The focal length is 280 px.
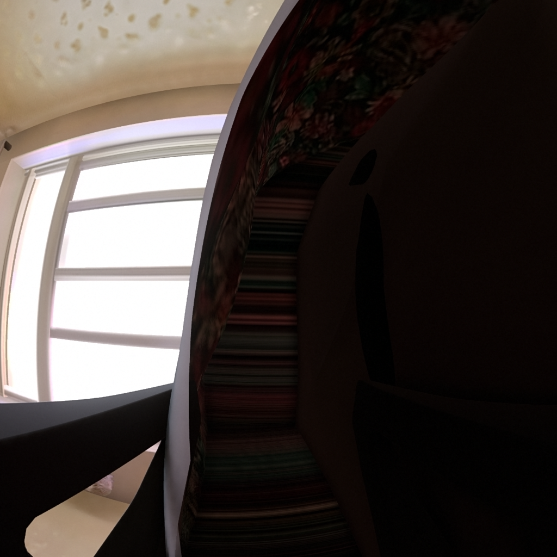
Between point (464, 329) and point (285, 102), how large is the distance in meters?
0.108

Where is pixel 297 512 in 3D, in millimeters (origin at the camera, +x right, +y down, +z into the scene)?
(8, 100, 88)

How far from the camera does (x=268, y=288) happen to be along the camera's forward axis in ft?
0.605

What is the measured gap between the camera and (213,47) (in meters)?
1.010

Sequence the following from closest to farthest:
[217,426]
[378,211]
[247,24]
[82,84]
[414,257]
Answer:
[414,257]
[378,211]
[217,426]
[247,24]
[82,84]

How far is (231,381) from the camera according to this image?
0.582 feet

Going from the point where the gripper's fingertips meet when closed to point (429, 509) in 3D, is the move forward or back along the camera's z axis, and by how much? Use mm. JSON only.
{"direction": "back", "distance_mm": 30}

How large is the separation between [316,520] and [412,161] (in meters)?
0.134

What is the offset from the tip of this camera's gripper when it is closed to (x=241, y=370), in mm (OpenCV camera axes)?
(-24, 28, 109)

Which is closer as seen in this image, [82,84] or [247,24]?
[247,24]

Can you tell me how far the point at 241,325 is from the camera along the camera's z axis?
18.1 cm

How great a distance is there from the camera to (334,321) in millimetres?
126

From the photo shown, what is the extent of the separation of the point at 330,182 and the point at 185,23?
54.39 inches

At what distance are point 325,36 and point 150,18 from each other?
56.58 inches

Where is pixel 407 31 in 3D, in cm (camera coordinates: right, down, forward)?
(5.5, -10.6, 7.5)

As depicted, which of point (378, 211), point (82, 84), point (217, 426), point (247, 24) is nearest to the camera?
point (378, 211)

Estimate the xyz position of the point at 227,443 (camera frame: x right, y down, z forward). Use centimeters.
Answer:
(-3.3, 10.7, 15.5)

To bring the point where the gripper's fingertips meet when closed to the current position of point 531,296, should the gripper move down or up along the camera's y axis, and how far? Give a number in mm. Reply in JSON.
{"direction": "up", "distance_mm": 31}

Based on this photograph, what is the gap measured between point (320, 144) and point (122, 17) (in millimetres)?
1432

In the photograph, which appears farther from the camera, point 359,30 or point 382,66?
point 382,66

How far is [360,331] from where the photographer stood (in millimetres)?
98

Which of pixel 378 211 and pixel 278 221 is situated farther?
pixel 278 221

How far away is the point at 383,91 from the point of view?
0.128 m

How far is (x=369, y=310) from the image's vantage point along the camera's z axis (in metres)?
0.086

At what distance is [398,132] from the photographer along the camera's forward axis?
8.4 centimetres

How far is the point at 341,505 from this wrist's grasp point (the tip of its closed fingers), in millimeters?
71

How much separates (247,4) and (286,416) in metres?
1.428
